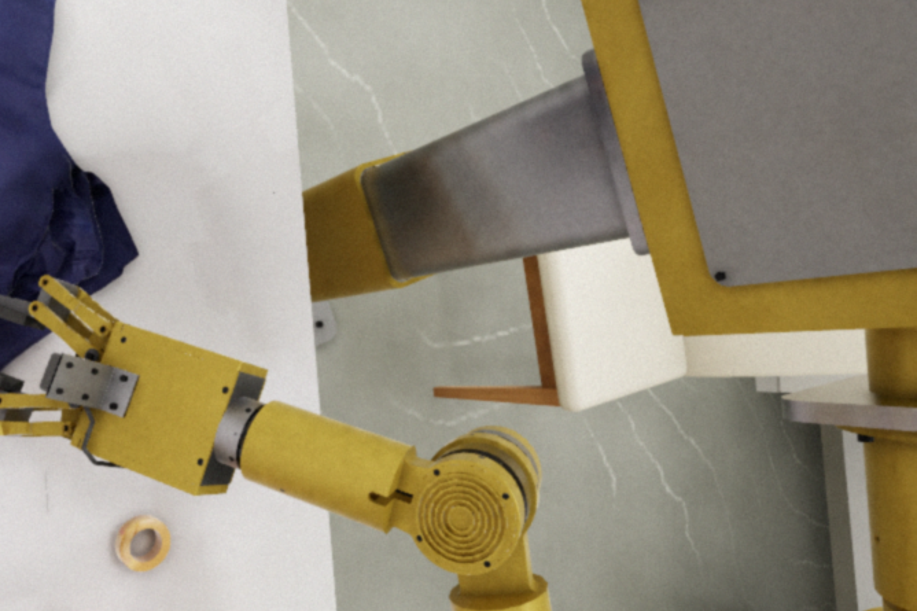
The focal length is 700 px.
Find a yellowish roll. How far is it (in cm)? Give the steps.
Location: (148, 521)
Edges: (123, 523), (161, 562)
Size in pixels = √((161 − 123)² + (562 − 523)²) = 54 px
Actual size ≈ 4.7 cm
Distance from the camera = focal length × actual size ÷ size in pixels = 700 × 4.7 ÷ 54 = 60.9 cm
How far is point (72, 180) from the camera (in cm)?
59.3
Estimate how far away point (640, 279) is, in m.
1.56
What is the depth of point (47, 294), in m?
0.47
